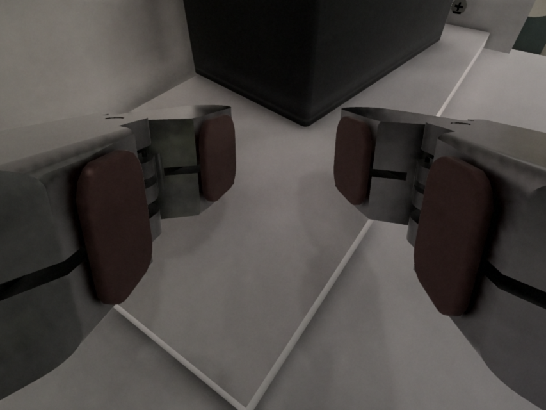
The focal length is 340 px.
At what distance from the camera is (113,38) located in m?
0.225

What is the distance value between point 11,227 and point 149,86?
0.797 feet

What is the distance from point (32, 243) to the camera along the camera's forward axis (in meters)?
0.051

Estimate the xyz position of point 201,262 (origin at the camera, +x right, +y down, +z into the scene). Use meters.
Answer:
(-0.032, 0.026, 0.151)

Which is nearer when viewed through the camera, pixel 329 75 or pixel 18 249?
pixel 18 249

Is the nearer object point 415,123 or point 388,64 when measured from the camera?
point 415,123

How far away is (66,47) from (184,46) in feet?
0.314

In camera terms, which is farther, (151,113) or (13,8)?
(13,8)

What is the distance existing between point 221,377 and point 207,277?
0.041m

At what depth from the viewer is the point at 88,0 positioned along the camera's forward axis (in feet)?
0.667

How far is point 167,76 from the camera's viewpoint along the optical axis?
0.274 metres

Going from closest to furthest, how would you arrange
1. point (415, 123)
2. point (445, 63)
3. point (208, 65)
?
point (415, 123) → point (208, 65) → point (445, 63)

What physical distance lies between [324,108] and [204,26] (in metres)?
0.103

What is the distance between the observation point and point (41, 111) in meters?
0.207

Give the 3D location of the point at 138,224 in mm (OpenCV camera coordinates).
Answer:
(-30, 4, 76)

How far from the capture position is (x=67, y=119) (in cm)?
9.1

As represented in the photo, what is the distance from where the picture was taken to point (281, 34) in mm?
194

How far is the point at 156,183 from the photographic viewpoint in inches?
4.13

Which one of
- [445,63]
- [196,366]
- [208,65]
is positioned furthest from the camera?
[445,63]

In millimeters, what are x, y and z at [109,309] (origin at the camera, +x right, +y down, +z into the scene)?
(-33, 21, 70)

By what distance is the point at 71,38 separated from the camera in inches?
8.04

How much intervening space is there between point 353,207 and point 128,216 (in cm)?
12.5

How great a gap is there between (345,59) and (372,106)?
0.043 m
